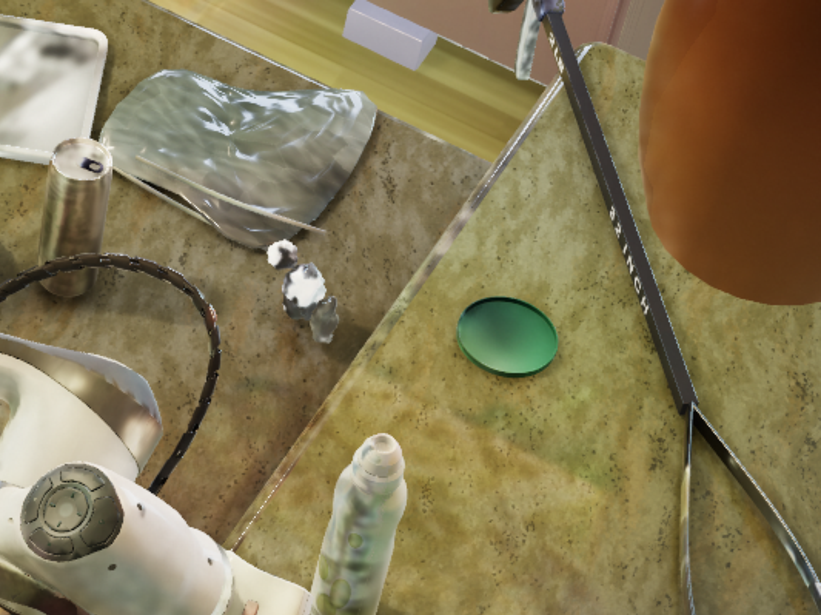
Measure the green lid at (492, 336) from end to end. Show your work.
Actual size ≈ 8.9 cm
Edge pixels: (456, 336), (557, 336)
Size in pixels = 557 - 456 = 101 px
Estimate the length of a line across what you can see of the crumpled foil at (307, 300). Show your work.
Actual size ≈ 9.8 cm
Edge pixels: (272, 244), (331, 337)
Size in pixels = √((331 - 272)² + (337 - 244)²) = 110 px
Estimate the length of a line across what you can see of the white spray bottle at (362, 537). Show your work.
Actual size ≈ 5.1 cm
Edge pixels: (326, 529), (394, 545)
Size in pixels = √((394 - 326)² + (545 - 529)²) = 70 px
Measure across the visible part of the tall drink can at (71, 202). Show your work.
Actual size ≈ 5.5 cm
Edge pixels: (45, 199), (107, 207)
Size in pixels = √((107 - 45)² + (207 - 199)²) = 63 px
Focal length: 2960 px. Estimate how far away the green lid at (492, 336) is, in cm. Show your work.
Distance from the camera = focal length · actual size / size in pixels = 2960 · 8.9 / 101 = 260.8 cm
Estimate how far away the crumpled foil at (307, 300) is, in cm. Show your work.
Distance from the camera = focal length · actual size / size in pixels = 2960 · 9.8 / 110 = 263.7 cm
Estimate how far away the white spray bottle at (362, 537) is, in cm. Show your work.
Distance from the camera = focal length · actual size / size in pixels = 2960 · 5.1 / 70 = 215.7 cm
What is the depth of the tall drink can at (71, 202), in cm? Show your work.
Distance from the camera = focal length · actual size / size in pixels = 2960 · 5.5 / 63 = 258.4 cm
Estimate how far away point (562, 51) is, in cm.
271.3
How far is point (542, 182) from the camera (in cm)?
261.7
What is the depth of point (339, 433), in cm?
238.6
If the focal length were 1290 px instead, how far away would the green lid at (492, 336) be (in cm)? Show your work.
Distance from the camera = focal length · actual size / size in pixels = 1290 · 8.9 / 101 = 113.7 cm
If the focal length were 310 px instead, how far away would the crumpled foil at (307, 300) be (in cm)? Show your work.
Distance from the camera = focal length · actual size / size in pixels = 310 · 9.8 / 110 = 27.6 cm
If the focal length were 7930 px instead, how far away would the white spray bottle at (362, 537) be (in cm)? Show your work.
Distance from the camera = focal length · actual size / size in pixels = 7930 · 5.1 / 70 = 577.8 cm
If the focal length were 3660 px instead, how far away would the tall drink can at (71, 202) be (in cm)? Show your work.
Distance from the camera = focal length · actual size / size in pixels = 3660 · 5.5 / 63 = 319.5 cm
